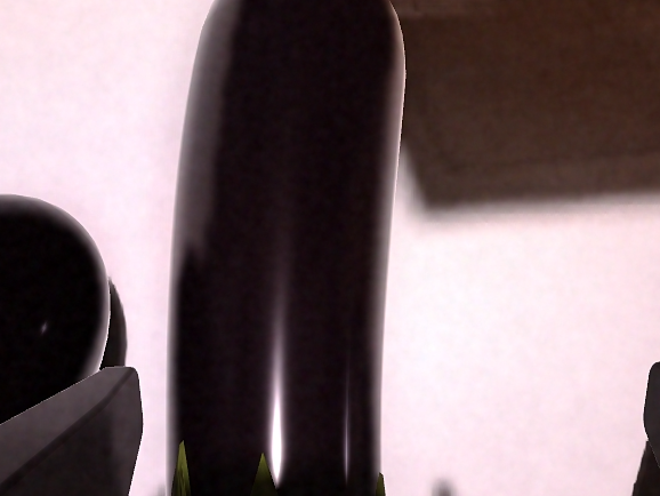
camera range to the spot at pixel 461,108 (cm) = 27.5
farther target (the spot at pixel 354,215, the spot at pixel 547,231) = spot at pixel 547,231
range the spot at pixel 547,231 to the spot at pixel 74,372 (cm) = 17.0
